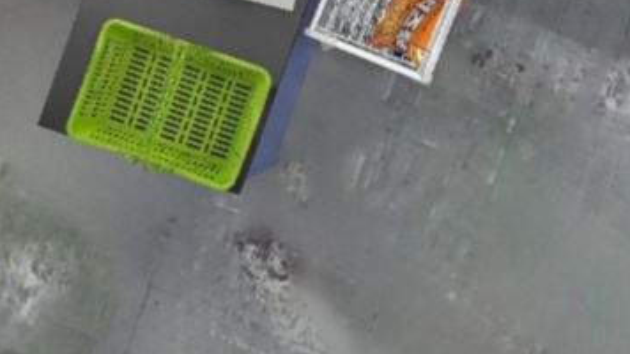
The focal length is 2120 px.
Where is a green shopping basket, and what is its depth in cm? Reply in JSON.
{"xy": [124, 34], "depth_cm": 426.3}
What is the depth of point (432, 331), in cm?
526.5
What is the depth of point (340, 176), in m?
5.26
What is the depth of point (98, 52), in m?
4.16
